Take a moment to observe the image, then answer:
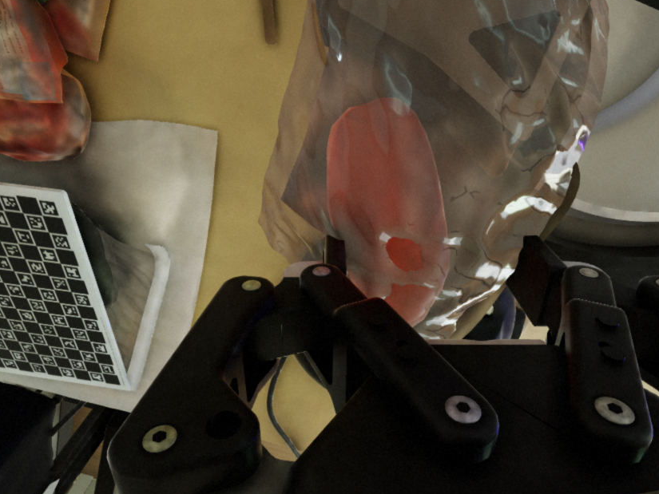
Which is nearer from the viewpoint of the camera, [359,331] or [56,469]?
[359,331]

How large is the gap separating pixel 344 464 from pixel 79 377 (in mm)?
634

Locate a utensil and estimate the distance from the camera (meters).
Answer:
(269, 30), 0.396 meters

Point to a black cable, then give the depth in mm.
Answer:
[284,358], 558 mm

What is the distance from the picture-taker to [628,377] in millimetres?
80

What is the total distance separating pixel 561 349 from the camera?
9.6 cm

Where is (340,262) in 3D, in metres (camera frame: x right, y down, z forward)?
(0.003, 0.004, 0.132)

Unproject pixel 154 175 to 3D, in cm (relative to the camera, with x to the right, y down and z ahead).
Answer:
(-18.4, -7.6, 47.1)

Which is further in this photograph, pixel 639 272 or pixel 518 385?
pixel 639 272

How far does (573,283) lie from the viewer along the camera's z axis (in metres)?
0.116

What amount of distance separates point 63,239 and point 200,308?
0.166 meters

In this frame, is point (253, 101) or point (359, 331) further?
point (253, 101)

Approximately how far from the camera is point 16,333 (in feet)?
1.833

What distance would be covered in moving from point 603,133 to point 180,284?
0.455 metres

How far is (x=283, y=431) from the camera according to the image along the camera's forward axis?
60.5 cm

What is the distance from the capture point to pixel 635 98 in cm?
33.1

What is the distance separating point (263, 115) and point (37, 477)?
1.080 metres

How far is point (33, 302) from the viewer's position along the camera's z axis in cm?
51.9

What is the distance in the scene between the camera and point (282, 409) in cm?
61.6
